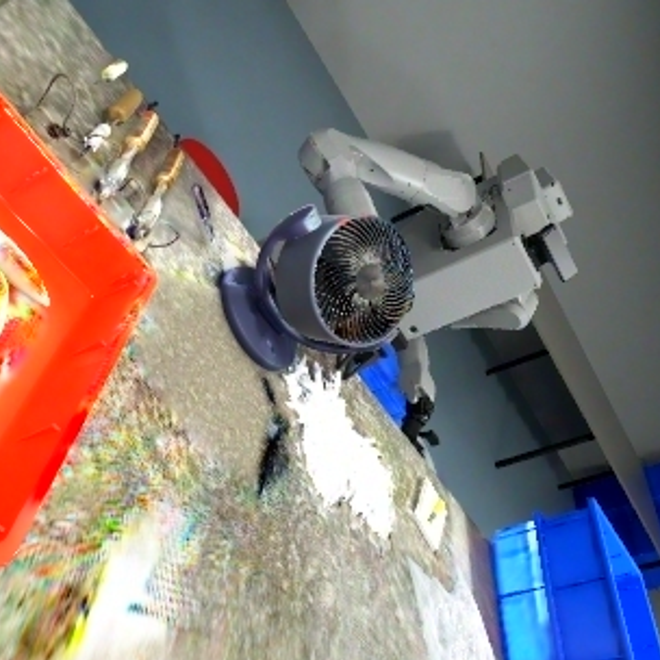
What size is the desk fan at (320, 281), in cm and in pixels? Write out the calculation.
Actual size ≈ 31.7 cm
Edges: (221, 303), (412, 262)
Apparent size = √((412 − 221)² + (303 − 262)²) = 195 px
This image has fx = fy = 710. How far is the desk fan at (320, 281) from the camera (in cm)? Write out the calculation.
Depth = focal length × actual size ÷ apparent size = 710 × 31.7 ÷ 195 = 115.4 cm
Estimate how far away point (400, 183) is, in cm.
182.4
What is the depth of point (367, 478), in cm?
131.9
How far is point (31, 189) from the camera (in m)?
0.81
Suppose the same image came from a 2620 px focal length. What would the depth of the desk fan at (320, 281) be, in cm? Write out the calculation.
Depth = focal length × actual size ÷ apparent size = 2620 × 31.7 ÷ 195 = 425.9 cm
